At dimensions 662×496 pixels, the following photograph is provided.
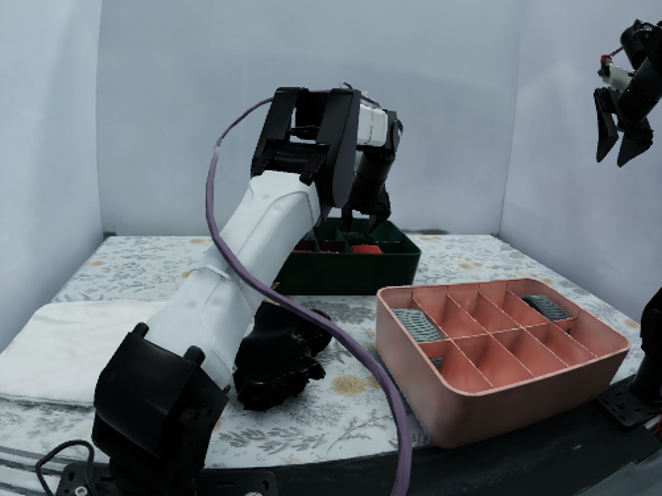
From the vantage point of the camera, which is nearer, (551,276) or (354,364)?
(354,364)

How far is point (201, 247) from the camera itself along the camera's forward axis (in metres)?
0.86

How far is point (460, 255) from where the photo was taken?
3.104 ft

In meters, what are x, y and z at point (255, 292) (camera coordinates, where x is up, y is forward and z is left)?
(-0.035, 0.297, 0.059)

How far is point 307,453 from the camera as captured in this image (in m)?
0.34

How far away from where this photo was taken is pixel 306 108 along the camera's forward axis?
16.08 inches

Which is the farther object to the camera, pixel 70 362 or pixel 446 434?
pixel 70 362

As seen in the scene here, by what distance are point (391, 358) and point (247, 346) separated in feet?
0.59

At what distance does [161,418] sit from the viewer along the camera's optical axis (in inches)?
7.83

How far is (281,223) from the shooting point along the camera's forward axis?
1.043 feet

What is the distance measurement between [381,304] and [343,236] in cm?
32.1

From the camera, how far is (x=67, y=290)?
0.59 meters

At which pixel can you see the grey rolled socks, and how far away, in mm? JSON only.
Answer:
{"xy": [553, 311], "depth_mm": 515}

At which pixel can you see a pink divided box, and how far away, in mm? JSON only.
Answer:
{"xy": [489, 335], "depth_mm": 452}

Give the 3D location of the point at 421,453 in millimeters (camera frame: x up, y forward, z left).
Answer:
(-213, 354, -95)

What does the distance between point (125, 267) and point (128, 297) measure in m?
0.14

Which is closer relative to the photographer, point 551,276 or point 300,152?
point 300,152

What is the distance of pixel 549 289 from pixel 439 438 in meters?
0.35

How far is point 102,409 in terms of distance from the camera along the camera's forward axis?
214 millimetres
